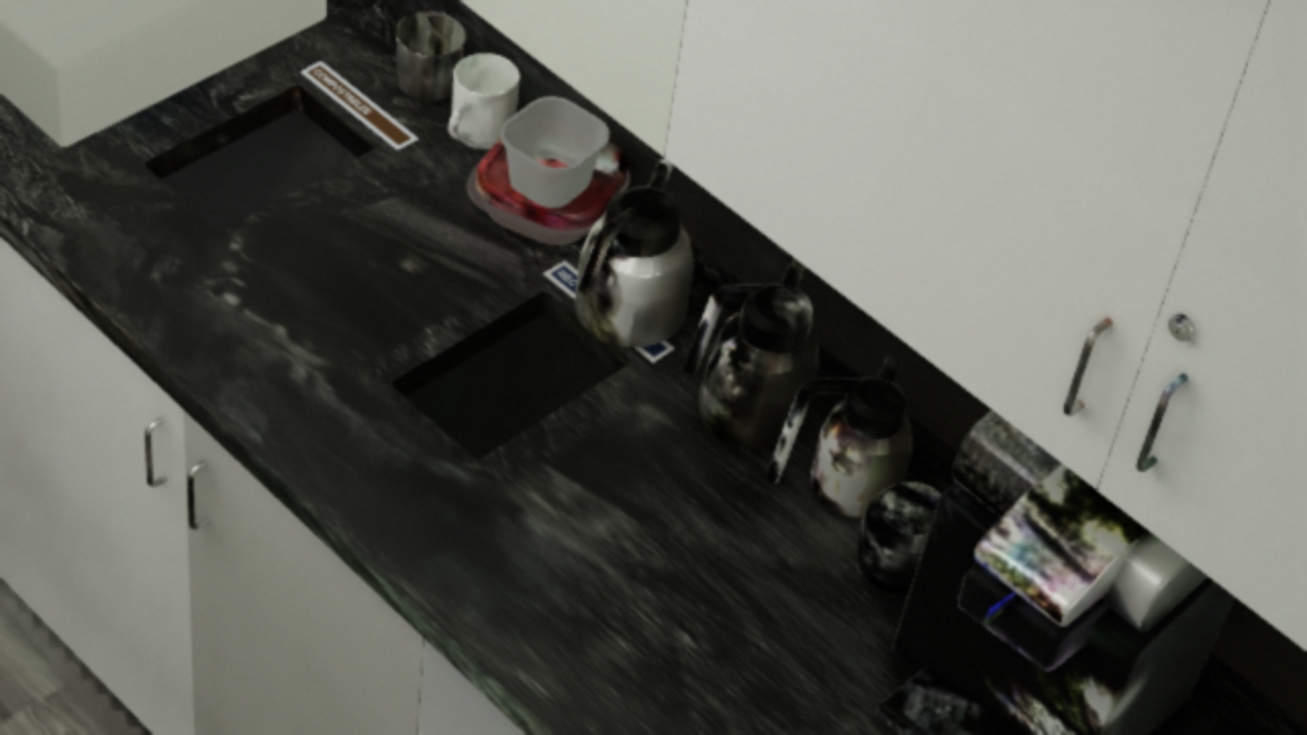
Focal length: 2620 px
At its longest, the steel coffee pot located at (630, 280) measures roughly 0.19m.
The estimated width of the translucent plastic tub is 0.12m.
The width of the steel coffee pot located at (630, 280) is 0.12m.
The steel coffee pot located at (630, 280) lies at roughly 2.90m from the camera.
